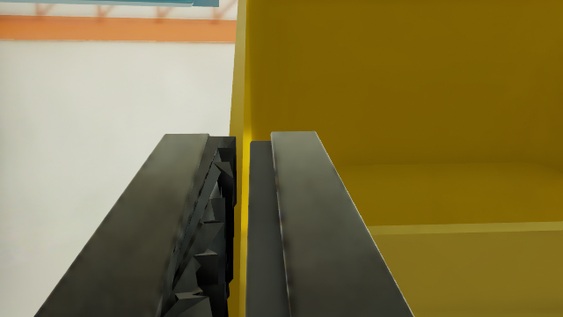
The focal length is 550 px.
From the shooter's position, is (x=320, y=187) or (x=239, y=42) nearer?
(x=320, y=187)

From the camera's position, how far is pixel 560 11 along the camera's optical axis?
201 mm

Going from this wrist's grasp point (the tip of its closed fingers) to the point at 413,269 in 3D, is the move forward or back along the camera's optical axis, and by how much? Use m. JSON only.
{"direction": "forward", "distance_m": 0.023}

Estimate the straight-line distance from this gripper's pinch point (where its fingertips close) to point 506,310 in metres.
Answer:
0.064

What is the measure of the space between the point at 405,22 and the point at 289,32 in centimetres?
4.2

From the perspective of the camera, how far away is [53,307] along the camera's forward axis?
3.6 cm

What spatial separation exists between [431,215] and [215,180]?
15.9cm

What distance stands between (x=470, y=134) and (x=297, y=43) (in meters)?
0.083

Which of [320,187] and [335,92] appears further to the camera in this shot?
[335,92]

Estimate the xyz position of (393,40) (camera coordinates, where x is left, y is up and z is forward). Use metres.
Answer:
(-0.042, 0.044, 0.204)

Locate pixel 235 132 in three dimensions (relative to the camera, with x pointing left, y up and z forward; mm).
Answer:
(8, 5, 97)

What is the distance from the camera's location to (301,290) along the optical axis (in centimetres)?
3.8

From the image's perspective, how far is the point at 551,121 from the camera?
22.4cm

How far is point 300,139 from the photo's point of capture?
75mm

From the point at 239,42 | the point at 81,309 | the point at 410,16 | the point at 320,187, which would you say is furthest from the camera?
the point at 410,16

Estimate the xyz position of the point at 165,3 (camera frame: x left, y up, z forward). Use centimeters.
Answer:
(11.6, 15.5, 55.2)

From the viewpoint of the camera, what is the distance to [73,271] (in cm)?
4.1

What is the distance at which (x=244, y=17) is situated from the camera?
0.150m

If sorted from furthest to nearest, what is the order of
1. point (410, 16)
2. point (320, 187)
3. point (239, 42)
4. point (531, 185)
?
point (531, 185), point (410, 16), point (239, 42), point (320, 187)

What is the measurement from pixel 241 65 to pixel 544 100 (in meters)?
0.151

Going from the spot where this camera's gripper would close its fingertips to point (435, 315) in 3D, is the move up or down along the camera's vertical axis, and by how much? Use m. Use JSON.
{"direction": "down", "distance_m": 0.022}

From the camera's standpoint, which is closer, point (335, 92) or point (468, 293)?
point (468, 293)

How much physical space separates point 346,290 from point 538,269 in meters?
0.084

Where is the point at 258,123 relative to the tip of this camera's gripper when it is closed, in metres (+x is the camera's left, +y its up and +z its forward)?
(0.003, 0.024, 0.130)

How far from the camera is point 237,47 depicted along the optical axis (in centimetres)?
13.1

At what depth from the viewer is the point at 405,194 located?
0.217m

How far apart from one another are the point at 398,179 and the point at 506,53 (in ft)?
0.208
